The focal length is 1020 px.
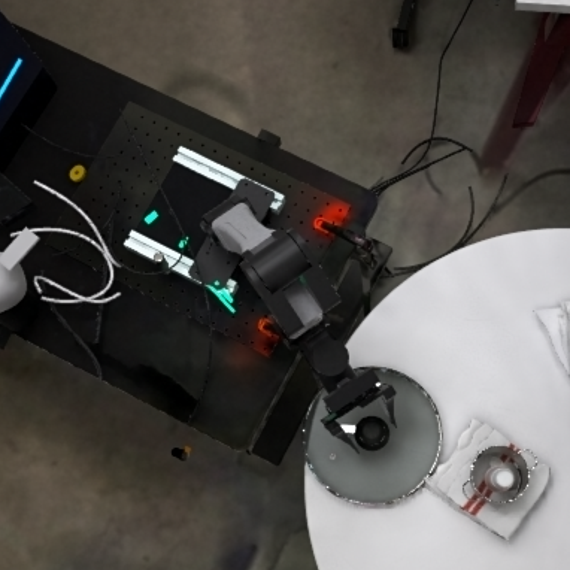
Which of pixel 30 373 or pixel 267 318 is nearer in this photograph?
pixel 267 318

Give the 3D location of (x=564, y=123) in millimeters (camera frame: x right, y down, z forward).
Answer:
(736, -424, 2692)

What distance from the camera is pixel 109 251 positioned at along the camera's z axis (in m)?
1.809

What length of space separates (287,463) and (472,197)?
0.832 meters

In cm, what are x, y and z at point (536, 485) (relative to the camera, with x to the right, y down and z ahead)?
(42.7, 34.0, 169.4)

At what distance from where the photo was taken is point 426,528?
170.8 centimetres

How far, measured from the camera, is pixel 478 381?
69.78 inches

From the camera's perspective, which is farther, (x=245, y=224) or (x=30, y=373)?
(x=30, y=373)

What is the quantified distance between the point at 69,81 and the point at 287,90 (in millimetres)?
960

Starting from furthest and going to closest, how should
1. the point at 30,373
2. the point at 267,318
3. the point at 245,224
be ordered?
the point at 30,373, the point at 267,318, the point at 245,224

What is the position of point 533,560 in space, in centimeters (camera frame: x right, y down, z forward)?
(41.9, 46.4, 167.8)

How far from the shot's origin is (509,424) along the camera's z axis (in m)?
1.746

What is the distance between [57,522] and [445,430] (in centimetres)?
118.6

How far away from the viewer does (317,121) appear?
2.756m

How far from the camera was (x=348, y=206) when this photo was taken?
1799 millimetres

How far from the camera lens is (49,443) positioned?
2570 millimetres

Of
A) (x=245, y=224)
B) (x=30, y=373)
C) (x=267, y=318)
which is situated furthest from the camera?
(x=30, y=373)

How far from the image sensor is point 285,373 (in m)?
1.739

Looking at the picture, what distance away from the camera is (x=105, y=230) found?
1.832 m

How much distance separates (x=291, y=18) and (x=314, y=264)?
5.263 feet

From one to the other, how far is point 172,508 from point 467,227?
1.033 meters

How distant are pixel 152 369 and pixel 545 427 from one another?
2.258 feet

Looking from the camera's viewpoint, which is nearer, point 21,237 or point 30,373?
point 21,237
